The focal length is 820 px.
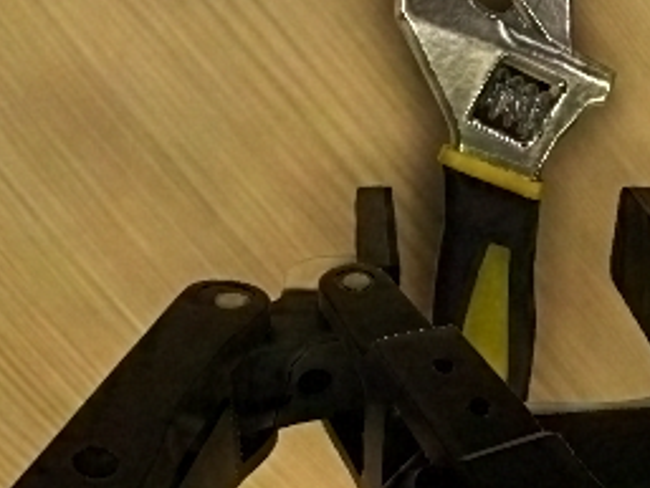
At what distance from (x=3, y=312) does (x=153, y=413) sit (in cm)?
14.2

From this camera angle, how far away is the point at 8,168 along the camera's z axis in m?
0.21

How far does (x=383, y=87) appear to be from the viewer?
199 millimetres

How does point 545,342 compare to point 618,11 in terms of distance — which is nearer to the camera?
point 618,11

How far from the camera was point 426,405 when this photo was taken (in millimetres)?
89

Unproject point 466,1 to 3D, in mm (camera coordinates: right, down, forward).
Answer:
(33, -56, 181)

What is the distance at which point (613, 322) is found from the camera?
0.704ft

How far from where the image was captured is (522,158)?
19.2 centimetres

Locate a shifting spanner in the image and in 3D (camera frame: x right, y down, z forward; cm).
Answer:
[481,152], at (3.7, -2.1, 19.3)

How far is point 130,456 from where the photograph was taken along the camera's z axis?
87 mm

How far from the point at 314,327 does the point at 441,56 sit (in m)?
0.09

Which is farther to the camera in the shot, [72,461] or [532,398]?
[532,398]

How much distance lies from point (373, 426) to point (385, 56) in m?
0.12

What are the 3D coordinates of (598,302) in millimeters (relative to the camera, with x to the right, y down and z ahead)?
(73, 17, 213)

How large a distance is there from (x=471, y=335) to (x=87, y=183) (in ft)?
0.34

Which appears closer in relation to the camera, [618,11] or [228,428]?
[228,428]

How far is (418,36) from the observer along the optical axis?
0.601 feet

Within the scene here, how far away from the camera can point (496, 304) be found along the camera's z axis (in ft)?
0.64
